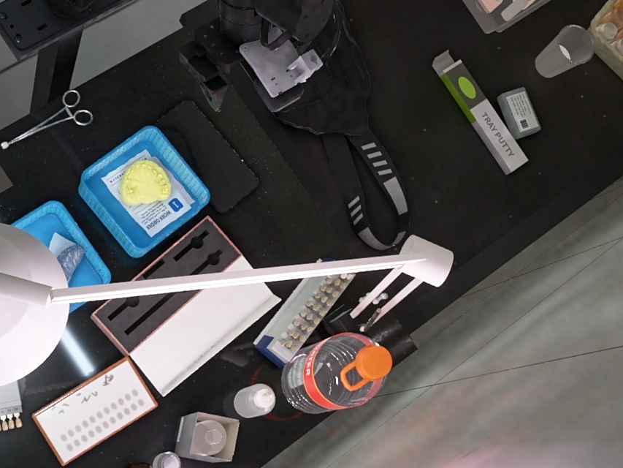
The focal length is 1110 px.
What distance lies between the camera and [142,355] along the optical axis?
1482 millimetres

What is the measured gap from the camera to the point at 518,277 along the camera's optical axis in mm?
2059

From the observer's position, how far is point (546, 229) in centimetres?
180.0

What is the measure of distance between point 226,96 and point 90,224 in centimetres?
27.4

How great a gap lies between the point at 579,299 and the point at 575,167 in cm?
40.3

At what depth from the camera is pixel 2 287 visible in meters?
0.917

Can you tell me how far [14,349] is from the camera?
981 mm

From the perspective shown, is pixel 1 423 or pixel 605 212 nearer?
pixel 1 423

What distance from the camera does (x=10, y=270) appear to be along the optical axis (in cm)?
96.8

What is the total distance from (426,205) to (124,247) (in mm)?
494

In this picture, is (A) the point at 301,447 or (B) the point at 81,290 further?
(A) the point at 301,447

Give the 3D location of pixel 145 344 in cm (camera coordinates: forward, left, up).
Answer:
(148.4, 22.0, -14.6)

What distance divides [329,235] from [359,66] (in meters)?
0.285

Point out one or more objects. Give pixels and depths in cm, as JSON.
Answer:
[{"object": "shade guide holder", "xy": [318, 291], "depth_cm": 154.1}, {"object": "white palette", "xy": [66, 436], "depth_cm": 144.1}, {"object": "blue basket", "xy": [102, 207], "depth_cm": 147.1}, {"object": "black waist bag", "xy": [323, 109], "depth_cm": 168.5}]

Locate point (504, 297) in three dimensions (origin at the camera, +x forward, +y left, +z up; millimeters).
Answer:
(1946, -337, -111)

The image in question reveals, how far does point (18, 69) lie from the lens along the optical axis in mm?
2315

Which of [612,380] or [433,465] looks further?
[433,465]

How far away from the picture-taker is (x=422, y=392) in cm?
159.5
